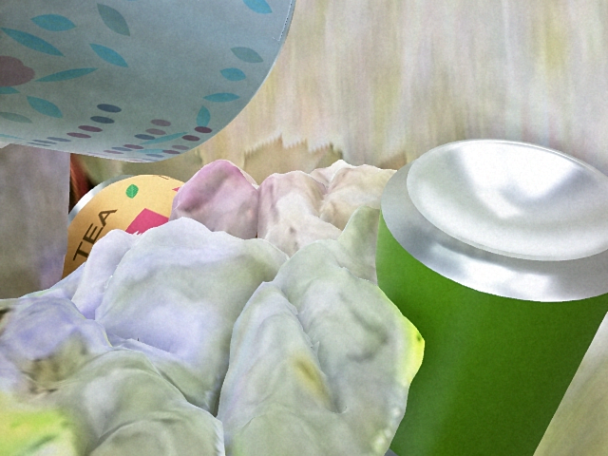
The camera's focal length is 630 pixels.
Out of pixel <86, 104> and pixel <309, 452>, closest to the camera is pixel <86, 104>.
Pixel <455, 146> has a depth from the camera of 6.2 inches.
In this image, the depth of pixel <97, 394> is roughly 4.0 inches.
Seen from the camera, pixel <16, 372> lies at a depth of 4.2 inches.
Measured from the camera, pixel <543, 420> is 5.8 inches away.
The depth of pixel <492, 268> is 4.9 inches.
